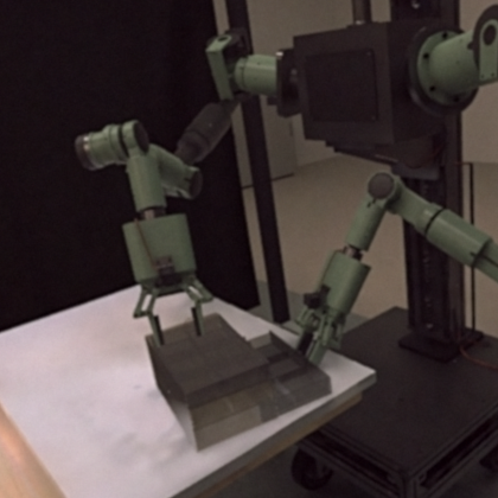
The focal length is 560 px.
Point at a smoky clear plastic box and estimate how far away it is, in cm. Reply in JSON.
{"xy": [260, 387], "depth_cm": 84.4}
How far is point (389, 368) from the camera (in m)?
1.502
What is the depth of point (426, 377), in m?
1.440
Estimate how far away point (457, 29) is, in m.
1.044
